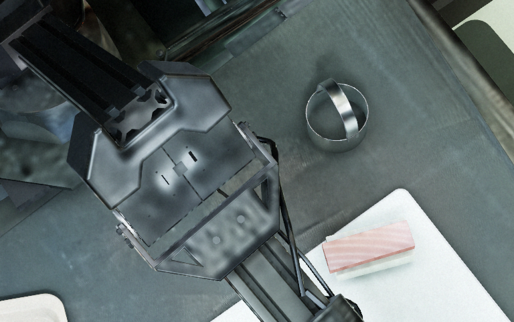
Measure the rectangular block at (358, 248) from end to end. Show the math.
Actual span ≈ 7.6 cm
Endpoints: (325, 259), (411, 233)
Apparent span = sqrt((411 - 325)^2 + (259 - 233)^2) = 90 px
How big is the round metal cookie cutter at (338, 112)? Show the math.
Actual span ≈ 6.4 cm
Endpoints: (324, 150), (349, 85)
Apparent span = sqrt((349 - 324)^2 + (150 - 85)^2) = 70 px
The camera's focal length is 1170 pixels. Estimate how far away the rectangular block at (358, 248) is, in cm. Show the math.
Distance = focal length * actual span / apparent span = 1170 * 7.6 / 90 = 98.8 cm
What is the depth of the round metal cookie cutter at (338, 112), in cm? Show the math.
Distance = focal length * actual span / apparent span = 1170 * 6.4 / 70 = 107.0 cm
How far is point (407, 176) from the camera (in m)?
1.055
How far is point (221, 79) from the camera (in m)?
1.100
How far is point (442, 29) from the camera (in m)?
1.100
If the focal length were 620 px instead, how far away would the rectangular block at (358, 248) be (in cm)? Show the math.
Distance = focal length * actual span / apparent span = 620 * 7.6 / 90 = 52.4 cm
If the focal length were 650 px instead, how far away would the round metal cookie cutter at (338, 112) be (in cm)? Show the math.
Distance = focal length * actual span / apparent span = 650 * 6.4 / 70 = 59.4 cm
